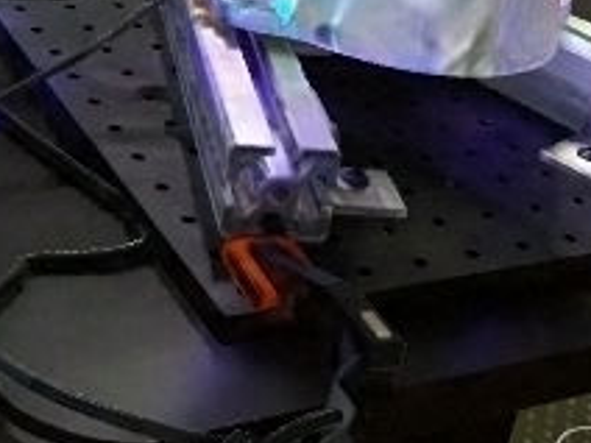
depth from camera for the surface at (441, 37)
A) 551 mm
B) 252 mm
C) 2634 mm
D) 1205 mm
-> A)
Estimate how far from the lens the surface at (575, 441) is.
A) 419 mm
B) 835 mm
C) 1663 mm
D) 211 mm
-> C)
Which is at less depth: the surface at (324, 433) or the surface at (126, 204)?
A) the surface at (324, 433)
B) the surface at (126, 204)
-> A)
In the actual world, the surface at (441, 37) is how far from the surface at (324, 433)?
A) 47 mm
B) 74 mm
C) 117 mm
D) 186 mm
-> D)
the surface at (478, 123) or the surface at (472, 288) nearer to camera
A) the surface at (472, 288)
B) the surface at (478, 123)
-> A)
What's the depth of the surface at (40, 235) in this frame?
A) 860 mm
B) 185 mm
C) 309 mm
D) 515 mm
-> D)
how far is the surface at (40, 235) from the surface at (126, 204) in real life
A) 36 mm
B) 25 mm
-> A)
